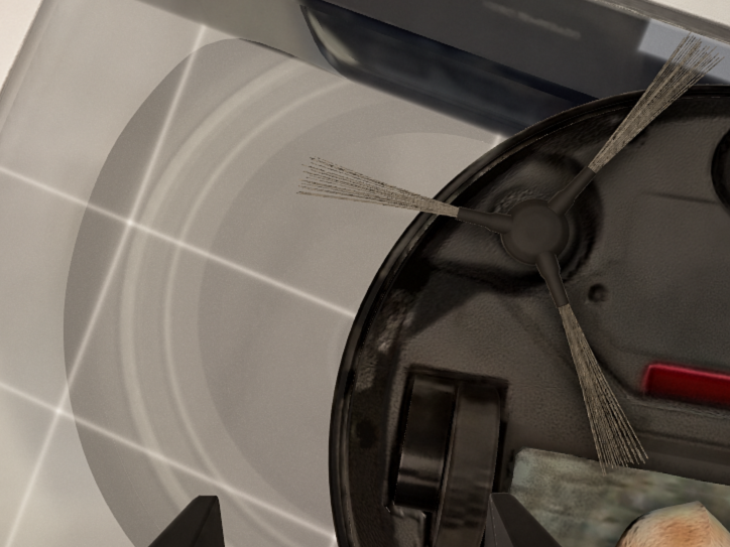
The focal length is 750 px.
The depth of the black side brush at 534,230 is 28cm.
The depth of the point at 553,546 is 9cm.
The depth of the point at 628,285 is 29cm.
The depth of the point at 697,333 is 28cm.
